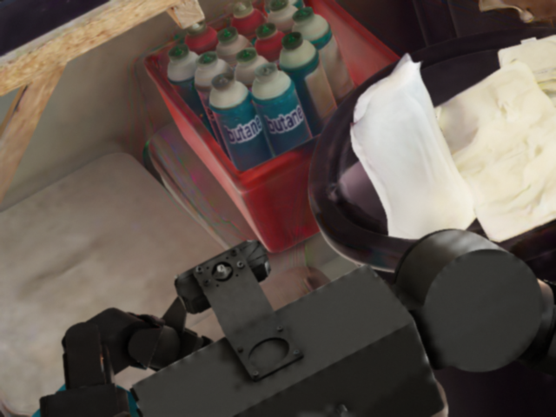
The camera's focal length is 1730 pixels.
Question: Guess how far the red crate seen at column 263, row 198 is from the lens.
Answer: 252 cm.

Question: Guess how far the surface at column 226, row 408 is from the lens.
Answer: 158 cm.

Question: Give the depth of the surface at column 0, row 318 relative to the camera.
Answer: 268 cm.

